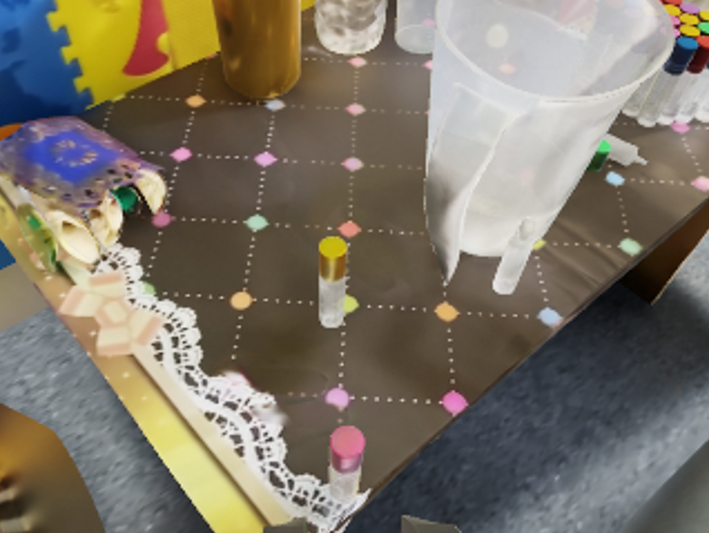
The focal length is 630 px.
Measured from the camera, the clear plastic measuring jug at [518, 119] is fourteen inches away.
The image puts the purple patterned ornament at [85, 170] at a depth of eighteen inches.
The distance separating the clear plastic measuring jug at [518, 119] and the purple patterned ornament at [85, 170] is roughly twelve inches.
